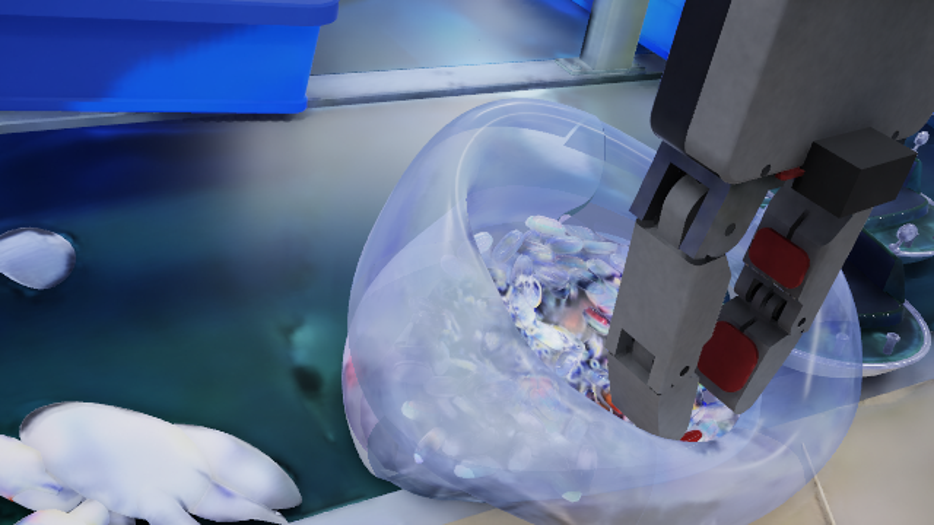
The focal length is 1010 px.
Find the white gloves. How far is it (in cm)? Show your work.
Location: (194, 470)
Opposite edges: (41, 452), (302, 500)
Apparent span = √((302 − 41)² + (500 − 452)²) = 265 px
Real span ≈ 11.7 cm
Depth = focal length × real span ÷ apparent span = 1010 × 11.7 ÷ 265 = 44.6 cm
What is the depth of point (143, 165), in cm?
70.5
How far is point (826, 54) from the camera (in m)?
0.36
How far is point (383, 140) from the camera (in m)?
0.80
